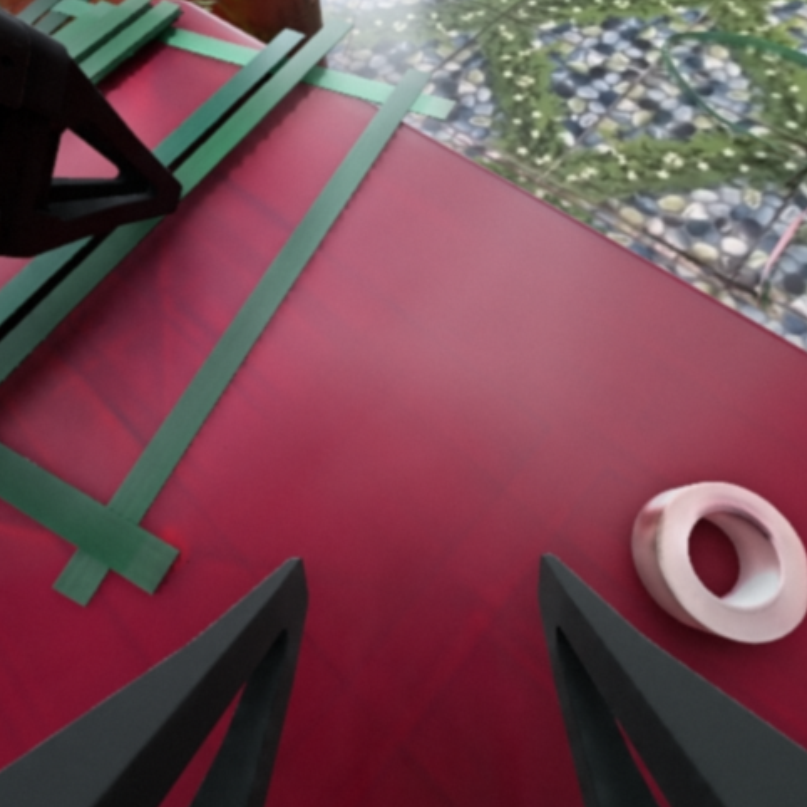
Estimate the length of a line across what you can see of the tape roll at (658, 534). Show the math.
Physical size ≈ 4.5 cm
Edges: (699, 629), (746, 489)
Size in the image = √((746 - 699)² + (629 - 489)²) = 148 px
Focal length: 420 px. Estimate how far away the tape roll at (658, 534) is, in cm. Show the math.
Depth = focal length × physical size / size in the image = 420 × 4.5 / 148 = 12.8 cm
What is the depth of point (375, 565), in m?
0.15
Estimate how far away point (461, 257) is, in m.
0.20
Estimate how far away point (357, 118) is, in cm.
23.4
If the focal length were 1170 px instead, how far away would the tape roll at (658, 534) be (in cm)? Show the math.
Depth = focal length × physical size / size in the image = 1170 × 4.5 / 148 = 35.6 cm
